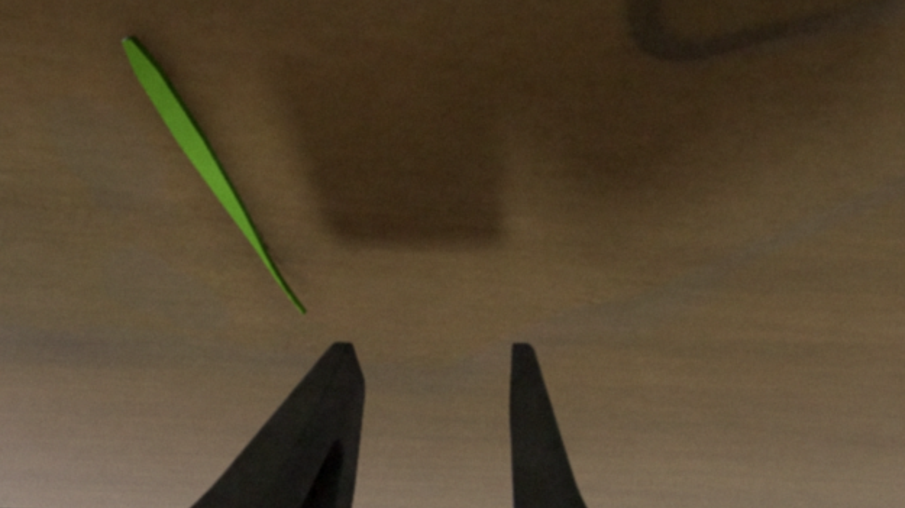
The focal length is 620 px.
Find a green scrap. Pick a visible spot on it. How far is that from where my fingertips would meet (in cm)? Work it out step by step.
Where the fingertips would meet: at (435, 362), depth ≈ 10.8 cm
Green scrap: at (142, 57), depth ≈ 12.7 cm
Forward = object depth - fingertip depth = 12.7 - 10.8 = 1.9 cm
Right of the fingertips ≈ -6.3 cm
Down from the fingertips ≈ -5.9 cm
Straight-line distance = sqrt(forward^2 + right^2 + down^2) = sqrt(1.9^2 + (-6.3)^2 + (-5.9)^2) = 8.8 cm
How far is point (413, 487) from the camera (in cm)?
27.6
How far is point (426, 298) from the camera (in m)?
0.184
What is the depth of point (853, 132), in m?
0.141
